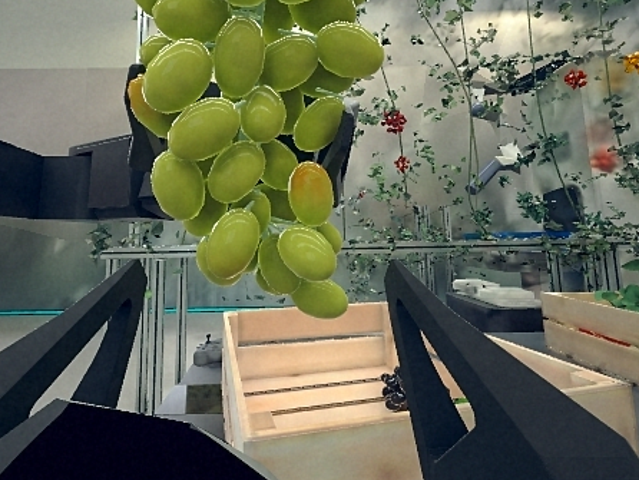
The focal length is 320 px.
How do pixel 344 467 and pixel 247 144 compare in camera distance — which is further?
pixel 344 467

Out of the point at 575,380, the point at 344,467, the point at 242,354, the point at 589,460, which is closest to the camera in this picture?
the point at 589,460

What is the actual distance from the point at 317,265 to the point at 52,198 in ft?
1.439

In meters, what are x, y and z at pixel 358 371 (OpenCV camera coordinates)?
(0.071, 0.265, 0.724)

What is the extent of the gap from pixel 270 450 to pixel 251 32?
0.271m

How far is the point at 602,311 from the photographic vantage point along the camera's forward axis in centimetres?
76.2

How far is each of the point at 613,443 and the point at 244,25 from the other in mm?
138

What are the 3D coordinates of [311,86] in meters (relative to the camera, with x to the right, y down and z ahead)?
(-0.004, -0.067, 0.131)

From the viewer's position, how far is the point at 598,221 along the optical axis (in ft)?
4.946

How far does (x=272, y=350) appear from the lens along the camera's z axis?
683 millimetres

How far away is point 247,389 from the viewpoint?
24.66 inches

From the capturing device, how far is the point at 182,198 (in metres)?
0.110

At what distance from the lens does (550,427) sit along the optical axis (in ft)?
0.240

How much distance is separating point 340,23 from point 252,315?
620 millimetres

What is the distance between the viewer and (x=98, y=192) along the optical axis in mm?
366

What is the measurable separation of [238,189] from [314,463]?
0.237 meters

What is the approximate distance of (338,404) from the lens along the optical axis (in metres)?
0.587

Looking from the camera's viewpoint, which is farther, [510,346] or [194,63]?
[510,346]

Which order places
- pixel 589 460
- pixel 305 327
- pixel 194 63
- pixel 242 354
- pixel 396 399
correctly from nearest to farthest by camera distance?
1. pixel 589 460
2. pixel 194 63
3. pixel 396 399
4. pixel 242 354
5. pixel 305 327

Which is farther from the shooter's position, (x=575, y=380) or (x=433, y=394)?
(x=575, y=380)

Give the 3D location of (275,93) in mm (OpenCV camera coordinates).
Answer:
(-18, -58, 119)

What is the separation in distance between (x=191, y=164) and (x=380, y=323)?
2.311 feet

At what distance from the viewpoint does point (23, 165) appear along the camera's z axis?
0.346 meters
